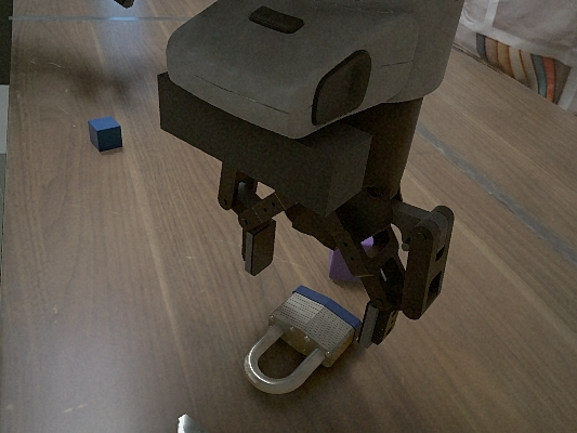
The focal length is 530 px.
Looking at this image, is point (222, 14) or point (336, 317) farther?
point (336, 317)

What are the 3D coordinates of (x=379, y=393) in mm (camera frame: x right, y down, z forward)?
(60, 117, 350)

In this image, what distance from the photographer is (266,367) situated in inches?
14.10

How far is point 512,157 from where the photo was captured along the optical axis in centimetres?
63.8

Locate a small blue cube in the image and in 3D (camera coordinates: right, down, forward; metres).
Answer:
(112, 138), at (-0.180, -0.080, 0.552)

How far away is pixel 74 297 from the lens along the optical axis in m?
0.39

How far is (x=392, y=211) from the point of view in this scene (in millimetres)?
268

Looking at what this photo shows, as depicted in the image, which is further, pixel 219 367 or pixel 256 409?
pixel 219 367

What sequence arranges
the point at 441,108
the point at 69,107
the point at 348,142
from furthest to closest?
the point at 441,108, the point at 69,107, the point at 348,142

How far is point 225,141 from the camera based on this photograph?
213 mm

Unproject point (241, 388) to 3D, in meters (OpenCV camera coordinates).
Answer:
(-0.030, 0.110, 0.344)

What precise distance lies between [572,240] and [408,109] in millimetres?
360

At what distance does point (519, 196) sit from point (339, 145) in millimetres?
443

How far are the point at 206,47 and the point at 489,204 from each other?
1.424ft

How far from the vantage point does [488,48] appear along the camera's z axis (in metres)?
0.88

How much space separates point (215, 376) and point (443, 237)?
17.8cm

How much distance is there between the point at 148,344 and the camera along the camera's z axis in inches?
14.34

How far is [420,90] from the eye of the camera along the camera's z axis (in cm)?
22.3
